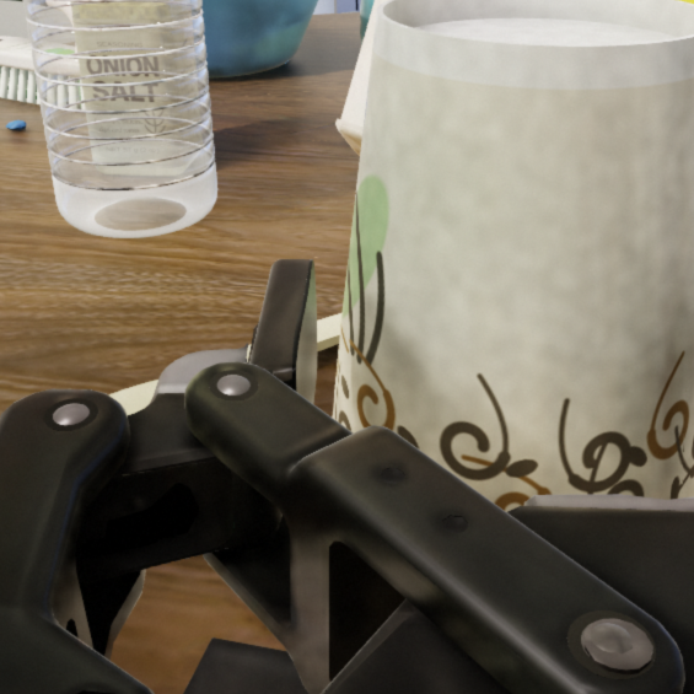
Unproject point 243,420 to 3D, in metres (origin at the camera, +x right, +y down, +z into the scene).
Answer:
(-0.012, 0.008, 0.108)

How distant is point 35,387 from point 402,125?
16.4cm

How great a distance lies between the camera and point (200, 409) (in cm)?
11.1

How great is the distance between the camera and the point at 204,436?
111 mm

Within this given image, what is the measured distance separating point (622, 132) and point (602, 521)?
64mm

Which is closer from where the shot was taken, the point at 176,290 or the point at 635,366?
the point at 635,366

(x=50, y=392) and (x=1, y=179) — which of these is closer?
(x=50, y=392)

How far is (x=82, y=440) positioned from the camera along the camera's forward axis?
10.6 cm

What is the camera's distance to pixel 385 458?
94 millimetres

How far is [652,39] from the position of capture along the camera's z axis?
16.1 cm

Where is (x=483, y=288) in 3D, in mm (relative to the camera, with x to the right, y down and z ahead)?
(21, -9, 145)

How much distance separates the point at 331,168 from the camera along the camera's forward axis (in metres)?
0.435

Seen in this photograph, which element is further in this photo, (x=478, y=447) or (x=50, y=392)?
(x=478, y=447)

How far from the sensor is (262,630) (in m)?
0.188

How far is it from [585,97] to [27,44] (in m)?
0.496

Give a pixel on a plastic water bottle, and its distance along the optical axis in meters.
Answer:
(144, 98), 0.330 meters

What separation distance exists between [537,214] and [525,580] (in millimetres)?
72

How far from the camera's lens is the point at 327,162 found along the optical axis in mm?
443
